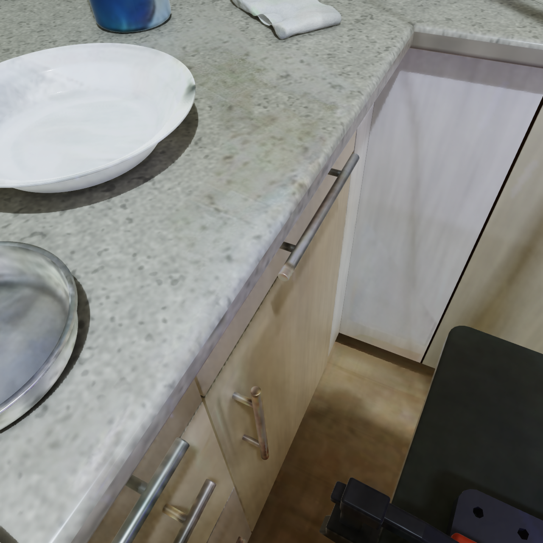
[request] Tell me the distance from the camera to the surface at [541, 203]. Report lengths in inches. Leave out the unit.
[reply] 26.1
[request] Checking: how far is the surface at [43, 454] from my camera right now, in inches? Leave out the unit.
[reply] 8.7
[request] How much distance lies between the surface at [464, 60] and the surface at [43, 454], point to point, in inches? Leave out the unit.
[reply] 24.7
